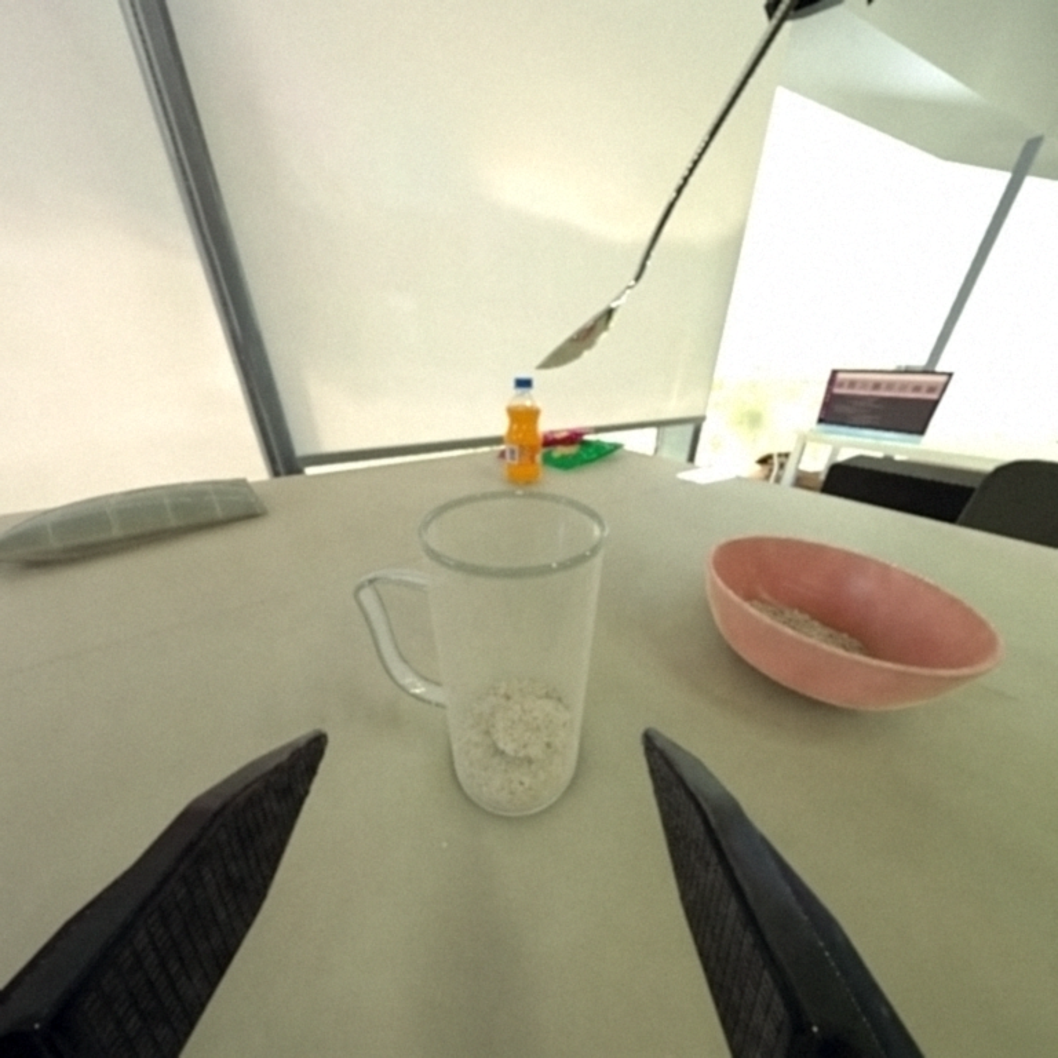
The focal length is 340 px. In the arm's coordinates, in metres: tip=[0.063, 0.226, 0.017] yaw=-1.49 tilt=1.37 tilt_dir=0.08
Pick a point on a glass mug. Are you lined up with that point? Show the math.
Glass mug: pixel (502, 671)
Going straight down, the gripper lands at: (501, 889)
Gap right in the image ≈ 0.001 m
Gap up in the image ≈ 0.021 m
Image right, in the arm's axes = (cos(yaw), sin(yaw)) = (cos(-1.49), sin(-1.49)) = (0.081, -0.997)
Image up, in the arm's axes = (-sin(yaw), cos(yaw)) = (0.997, 0.081)
Move = gap right · image right + gap up · image up = 0.001 · (0.081, -0.997) + 0.021 · (0.997, 0.081) = (0.021, 0.001) m
Goal = tip + move = (0.063, 0.226) + (0.021, 0.001) = (0.084, 0.227) m
Length of the move = √(0.021² + 0.001²) = 0.021 m
Lined up (within 0.02 m)? 0.021 ≥ 0.02, so no
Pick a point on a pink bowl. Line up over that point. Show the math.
Pink bowl: pixel (947, 638)
Going straight down, the gripper lands at: (501, 889)
Gap right in the image ≈ 0.245 m
Gap up in the image ≈ 0.091 m
Image right, in the arm's axes = (cos(yaw), sin(yaw)) = (cos(-1.49), sin(-1.49)) = (0.081, -0.997)
Image up, in the arm's axes = (-sin(yaw), cos(yaw)) = (0.997, 0.081)
Move = gap right · image right + gap up · image up = 0.245 · (0.081, -0.997) + 0.091 · (0.997, 0.081) = (0.111, -0.237) m
Goal = tip + move = (0.063, 0.226) + (0.111, -0.237) = (0.174, -0.011) m
Length of the move = √(0.111² + (-0.237)²) = 0.262 m
Lined up already (within 0.02 m)? 0.262 ≥ 0.02, so no
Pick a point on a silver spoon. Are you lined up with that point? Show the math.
Silver spoon: pixel (572, 350)
Going straight down, the gripper lands at: (501, 889)
Gap right in the image ≈ 0.026 m
Gap up in the image ≈ 0.104 m
Image right, in the arm's axes = (cos(yaw), sin(yaw)) = (cos(-1.49), sin(-1.49)) = (0.081, -0.997)
Image up, in the arm's axes = (-sin(yaw), cos(yaw)) = (0.997, 0.081)
Move = gap right · image right + gap up · image up = 0.026 · (0.081, -0.997) + 0.104 · (0.997, 0.081) = (0.106, -0.017) m
Goal = tip + move = (0.063, 0.226) + (0.106, -0.017) = (0.169, 0.209) m
Length of the move = √(0.106² + (-0.017)²) = 0.107 m
Lined up (within 0.02 m)? 0.107 ≥ 0.02, so no
